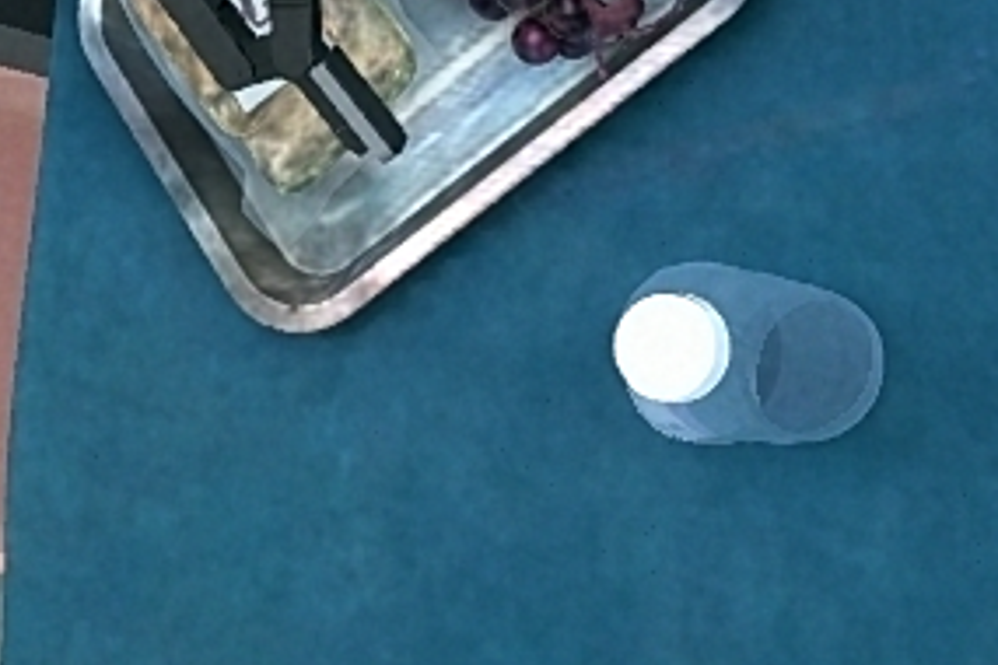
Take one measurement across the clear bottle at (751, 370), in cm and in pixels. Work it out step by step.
True span: about 5.4 cm
Edge pixels: (749, 440), (755, 273)
Span in the image = sqrt((755 - 749)^2 + (440 - 273)^2) = 167 px
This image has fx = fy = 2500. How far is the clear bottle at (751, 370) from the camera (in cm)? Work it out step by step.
Depth = focal length * true span / span in the image = 2500 * 5.4 / 167 = 80.8 cm
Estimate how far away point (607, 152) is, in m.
0.944
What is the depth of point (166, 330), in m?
0.996
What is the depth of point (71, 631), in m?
0.987
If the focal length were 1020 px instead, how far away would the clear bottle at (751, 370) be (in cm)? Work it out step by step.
Depth = focal length * true span / span in the image = 1020 * 5.4 / 167 = 33.0 cm
